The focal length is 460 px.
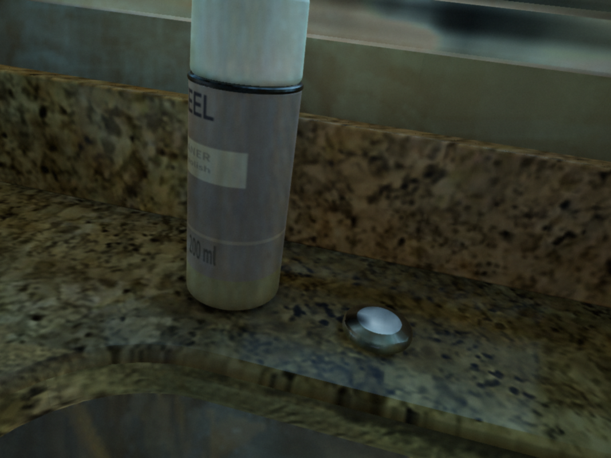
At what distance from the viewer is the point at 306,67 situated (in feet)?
1.064

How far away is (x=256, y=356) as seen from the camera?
244 mm

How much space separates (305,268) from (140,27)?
0.216m

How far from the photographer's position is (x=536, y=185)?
1.011 ft

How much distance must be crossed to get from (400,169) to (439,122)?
0.141ft

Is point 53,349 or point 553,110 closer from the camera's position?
point 53,349

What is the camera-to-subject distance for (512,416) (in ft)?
0.759

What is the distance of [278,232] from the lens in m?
0.267

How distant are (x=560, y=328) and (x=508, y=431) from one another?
0.368ft

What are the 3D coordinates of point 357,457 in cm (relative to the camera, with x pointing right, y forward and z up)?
(3.1, 27.7, -13.7)

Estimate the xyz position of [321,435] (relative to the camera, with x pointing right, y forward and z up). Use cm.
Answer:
(0.9, 27.7, -12.5)

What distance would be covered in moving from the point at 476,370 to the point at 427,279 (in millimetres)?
91

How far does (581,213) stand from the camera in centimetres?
31.0

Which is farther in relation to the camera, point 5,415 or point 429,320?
point 429,320

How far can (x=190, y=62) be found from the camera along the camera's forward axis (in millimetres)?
228

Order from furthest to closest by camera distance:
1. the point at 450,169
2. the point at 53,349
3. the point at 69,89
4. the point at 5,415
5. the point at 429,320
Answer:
the point at 69,89 > the point at 450,169 > the point at 429,320 > the point at 53,349 > the point at 5,415

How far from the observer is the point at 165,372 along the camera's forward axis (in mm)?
239
